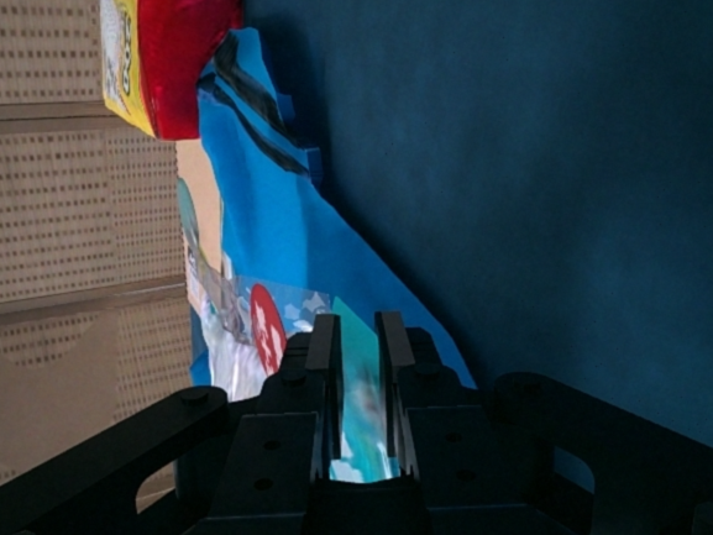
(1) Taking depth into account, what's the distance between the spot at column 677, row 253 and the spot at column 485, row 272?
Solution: 7.7 centimetres
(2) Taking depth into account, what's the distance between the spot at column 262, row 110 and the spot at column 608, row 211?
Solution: 21.5 centimetres
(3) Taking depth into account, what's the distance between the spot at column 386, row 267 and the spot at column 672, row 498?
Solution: 19.3 centimetres
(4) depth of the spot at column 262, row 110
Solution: 32.8 centimetres
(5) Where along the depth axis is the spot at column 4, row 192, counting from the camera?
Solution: 119.3 centimetres
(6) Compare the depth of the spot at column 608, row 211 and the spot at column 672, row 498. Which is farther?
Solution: The spot at column 608, row 211
